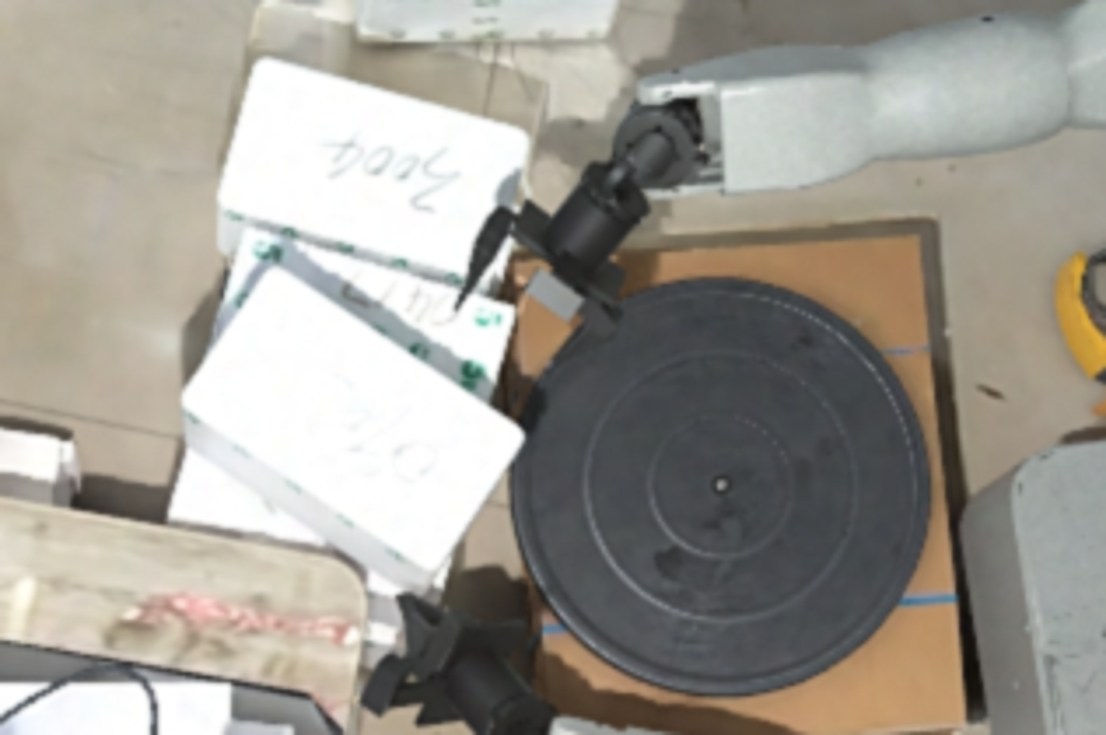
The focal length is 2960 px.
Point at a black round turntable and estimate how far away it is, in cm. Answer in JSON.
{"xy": [722, 425], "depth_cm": 279.7}
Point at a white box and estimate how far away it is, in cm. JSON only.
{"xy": [306, 407], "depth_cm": 242.5}
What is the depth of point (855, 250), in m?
2.836
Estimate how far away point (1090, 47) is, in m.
2.299
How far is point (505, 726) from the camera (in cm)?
231.7
